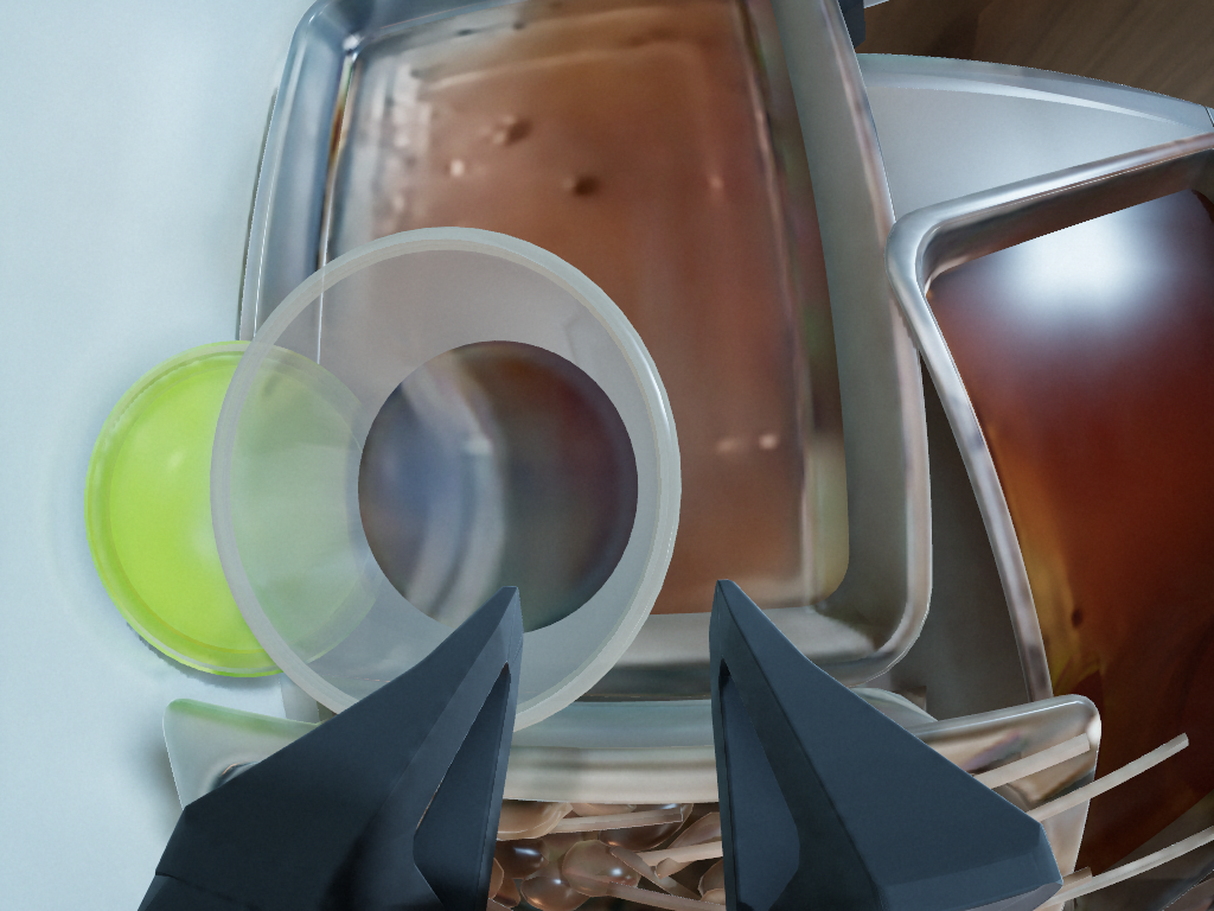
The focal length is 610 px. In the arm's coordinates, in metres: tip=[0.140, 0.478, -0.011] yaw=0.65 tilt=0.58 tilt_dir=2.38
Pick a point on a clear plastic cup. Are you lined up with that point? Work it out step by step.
Clear plastic cup: pixel (457, 365)
Going straight down, the gripper lands at: (634, 578)
Error right in the picture ≈ -0.072 m
Error up in the picture ≈ 0.066 m
Picture right, in the arm's axes = (cos(yaw), sin(yaw)) = (cos(0.65), sin(0.65)) = (0.796, 0.605)
Picture up, in the arm's axes = (-sin(yaw), cos(yaw)) = (-0.605, 0.796)
Move = error right × picture right + error up × picture up = -0.072 × (0.796, 0.605) + 0.066 × (-0.605, 0.796) = (-0.097, 0.009) m
New position = tip + move = (0.140, 0.478) + (-0.097, 0.009) = (0.043, 0.487) m
Length of the move = √((-0.097)² + 0.009²) = 0.097 m
Lined up (within 0.02 m)? 0.097 ≥ 0.02, so no
